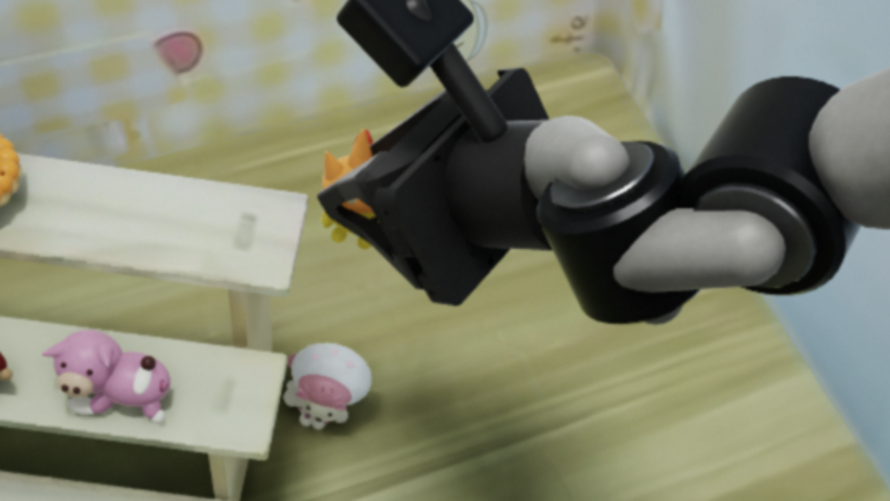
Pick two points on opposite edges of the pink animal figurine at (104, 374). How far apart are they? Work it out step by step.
Real size ≈ 5.9 cm
Edge pixels: (54, 368), (170, 382)
Apparent size = √((170 − 54)² + (382 − 368)²) = 117 px
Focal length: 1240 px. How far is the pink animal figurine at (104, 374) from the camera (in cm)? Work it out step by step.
Depth = focal length × real size / apparent size = 1240 × 5.9 / 117 = 62.5 cm
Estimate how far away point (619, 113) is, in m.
0.96
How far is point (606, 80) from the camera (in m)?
0.98
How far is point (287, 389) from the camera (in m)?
0.80
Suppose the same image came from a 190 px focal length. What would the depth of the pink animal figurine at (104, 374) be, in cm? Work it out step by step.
Depth = focal length × real size / apparent size = 190 × 5.9 / 117 = 9.6 cm
